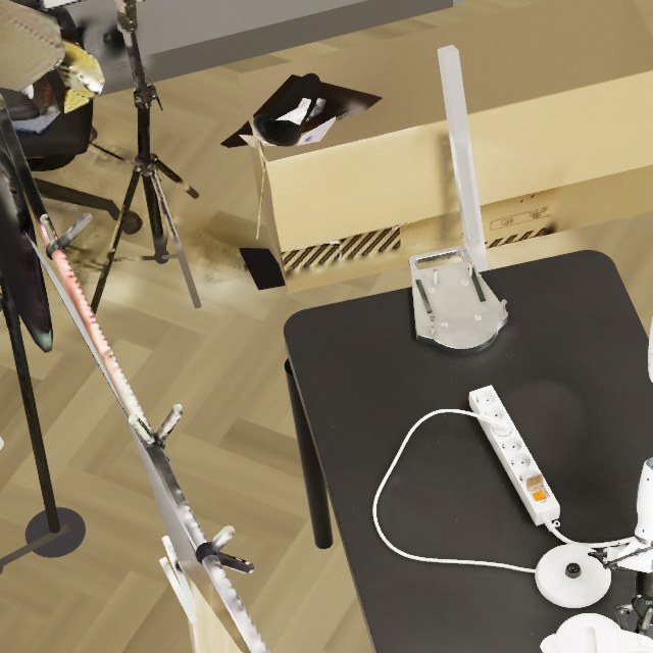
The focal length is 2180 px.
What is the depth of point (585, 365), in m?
4.31
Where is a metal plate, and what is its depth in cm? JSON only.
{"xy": [471, 309], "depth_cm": 440.2}
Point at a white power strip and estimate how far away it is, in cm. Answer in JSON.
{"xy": [544, 500], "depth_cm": 405.2}
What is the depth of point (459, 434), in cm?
421.7
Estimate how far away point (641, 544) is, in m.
3.69
